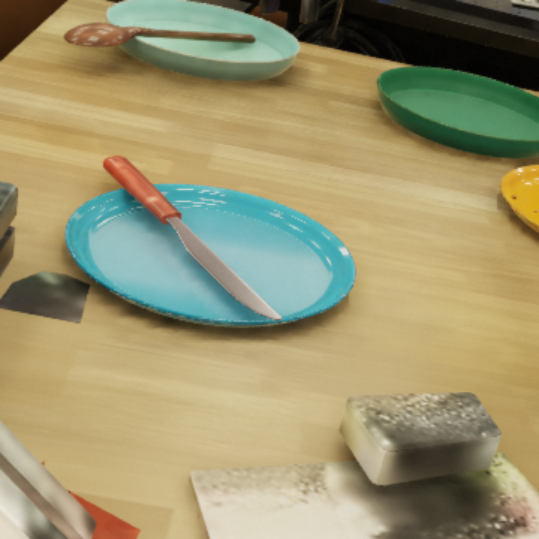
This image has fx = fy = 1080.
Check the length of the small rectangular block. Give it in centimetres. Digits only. 7.4
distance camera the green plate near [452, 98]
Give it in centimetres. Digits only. 106.9
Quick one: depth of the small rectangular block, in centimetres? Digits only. 50.3
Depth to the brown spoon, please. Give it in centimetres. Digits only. 91.5
